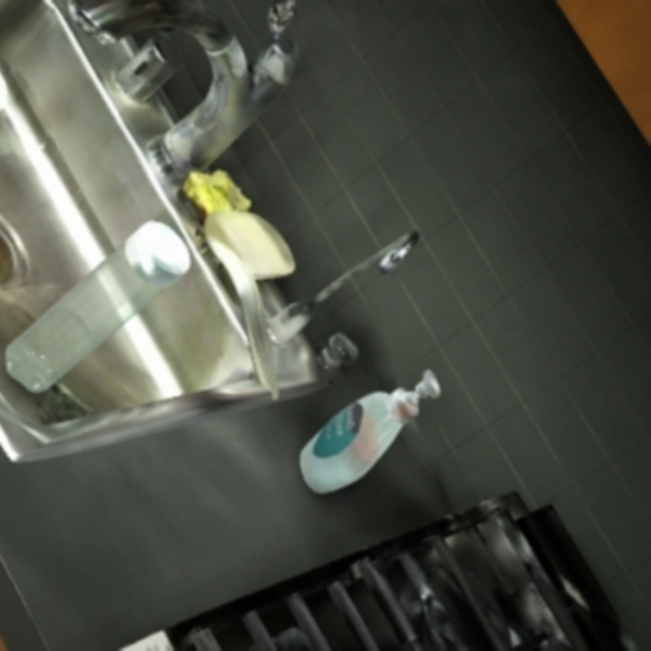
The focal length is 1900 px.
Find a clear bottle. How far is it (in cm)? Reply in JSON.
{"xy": [82, 312], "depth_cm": 173.6}
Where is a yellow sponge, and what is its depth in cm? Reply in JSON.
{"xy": [211, 187], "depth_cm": 193.4}
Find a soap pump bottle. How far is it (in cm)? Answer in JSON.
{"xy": [365, 426], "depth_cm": 177.2}
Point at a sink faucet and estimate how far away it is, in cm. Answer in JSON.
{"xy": [217, 119], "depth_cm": 189.6}
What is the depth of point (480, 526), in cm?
184.3
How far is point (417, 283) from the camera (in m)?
1.95
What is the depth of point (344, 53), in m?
1.97
